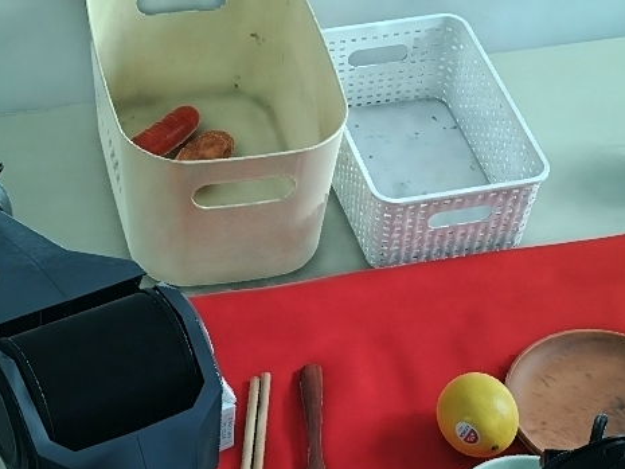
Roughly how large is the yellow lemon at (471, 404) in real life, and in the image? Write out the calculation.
Real size: about 6.2 cm
Edge pixels: (458, 377), (496, 454)
Size in the image = sqrt((496 - 458)^2 + (454 - 377)^2) = 86 px
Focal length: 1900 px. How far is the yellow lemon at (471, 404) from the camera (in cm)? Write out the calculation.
Distance = focal length * real size / size in the image = 1900 * 6.2 / 86 = 137.0 cm
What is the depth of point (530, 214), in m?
1.580
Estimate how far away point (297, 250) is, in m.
1.490
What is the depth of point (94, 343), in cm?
82.1
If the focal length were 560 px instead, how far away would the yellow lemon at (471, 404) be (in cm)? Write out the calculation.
Distance = focal length * real size / size in the image = 560 * 6.2 / 86 = 40.4 cm
